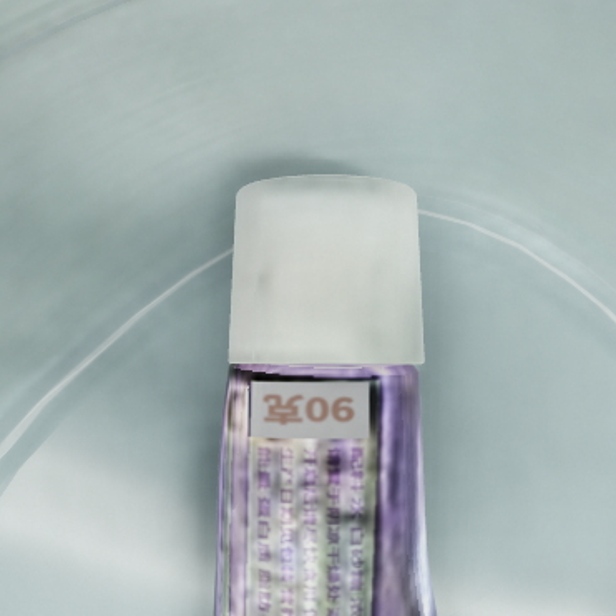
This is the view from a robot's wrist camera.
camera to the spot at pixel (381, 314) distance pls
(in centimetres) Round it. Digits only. 15
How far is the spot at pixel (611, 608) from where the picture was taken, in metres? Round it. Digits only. 0.18
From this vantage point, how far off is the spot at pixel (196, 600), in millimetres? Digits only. 179
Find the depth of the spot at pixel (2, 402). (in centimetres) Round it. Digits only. 18
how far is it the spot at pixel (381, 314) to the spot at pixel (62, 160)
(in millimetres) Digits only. 58
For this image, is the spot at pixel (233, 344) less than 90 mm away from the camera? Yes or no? no
